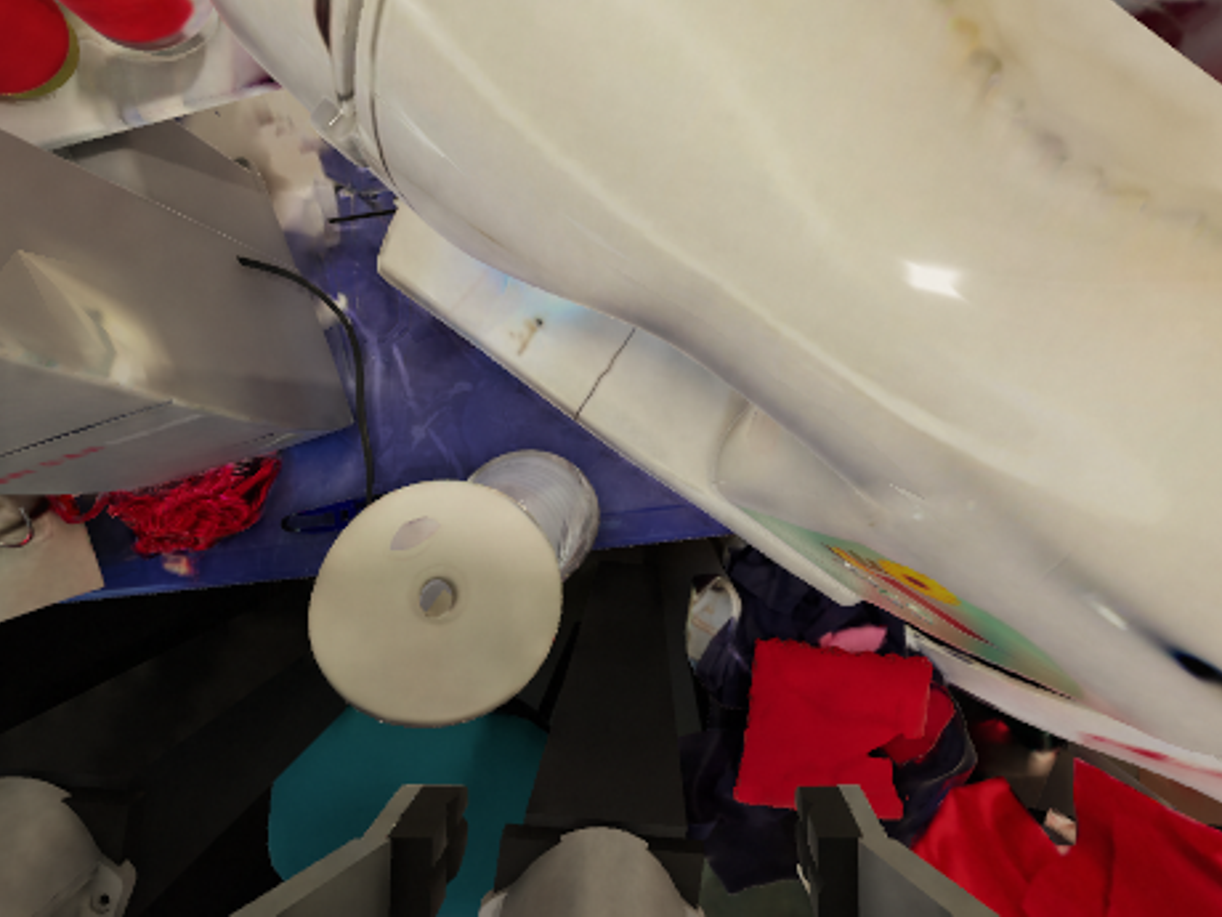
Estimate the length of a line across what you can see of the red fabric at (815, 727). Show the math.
Actual size: about 18.7 cm
Opposite edges: (746, 718), (892, 738)
Size in pixels = sqrt((892 - 746)^2 + (738 - 718)^2) = 147 px
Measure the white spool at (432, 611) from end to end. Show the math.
Actual size: about 20.4 cm
Opposite edges: (379, 719), (513, 451)
Size in pixels = sqrt((513 - 379)^2 + (719 - 451)^2) = 300 px
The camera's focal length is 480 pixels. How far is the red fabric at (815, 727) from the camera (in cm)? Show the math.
Distance from the camera = focal length * actual size / size in pixels = 480 * 18.7 / 147 = 61.1 cm
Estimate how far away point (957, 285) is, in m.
0.110
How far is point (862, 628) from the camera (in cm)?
66.1
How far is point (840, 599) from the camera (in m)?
0.341
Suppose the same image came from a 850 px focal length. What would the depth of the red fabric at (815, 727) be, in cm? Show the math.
Distance from the camera = focal length * actual size / size in pixels = 850 * 18.7 / 147 = 108.1 cm
